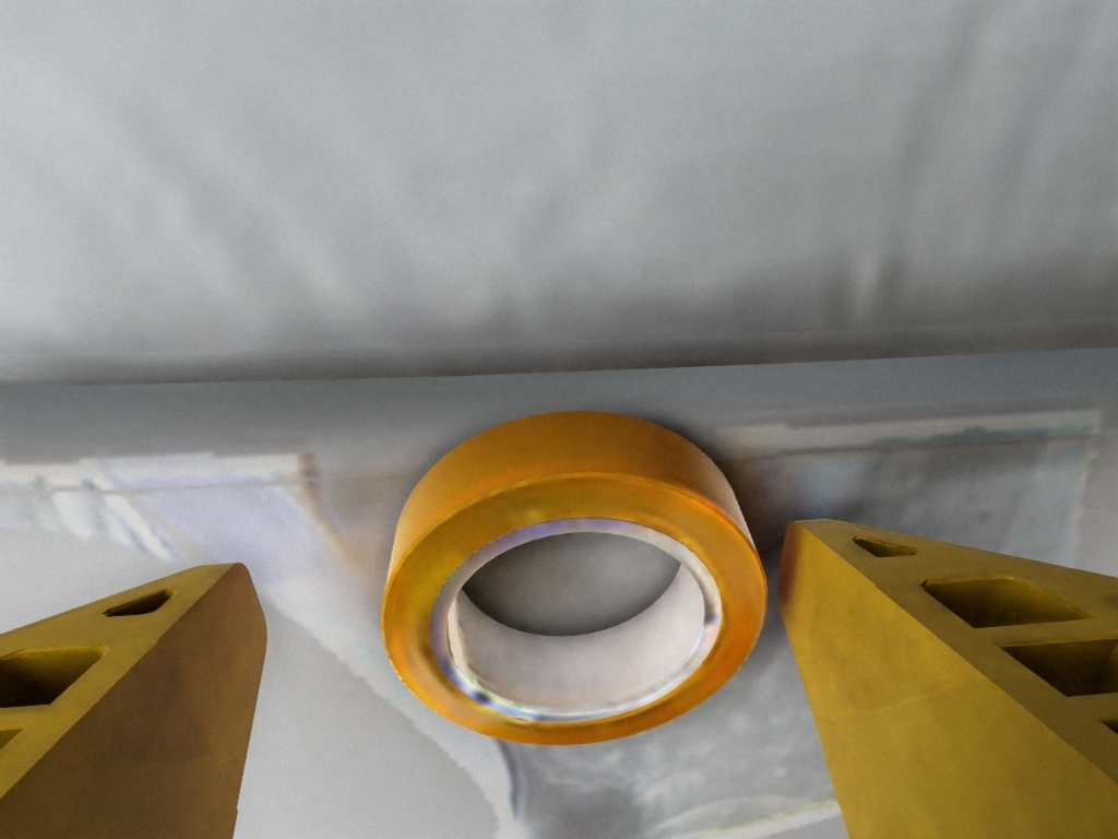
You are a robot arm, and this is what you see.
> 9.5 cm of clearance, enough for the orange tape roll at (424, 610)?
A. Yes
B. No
A. Yes
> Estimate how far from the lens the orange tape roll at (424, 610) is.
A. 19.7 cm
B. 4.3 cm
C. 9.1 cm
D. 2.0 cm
C. 9.1 cm
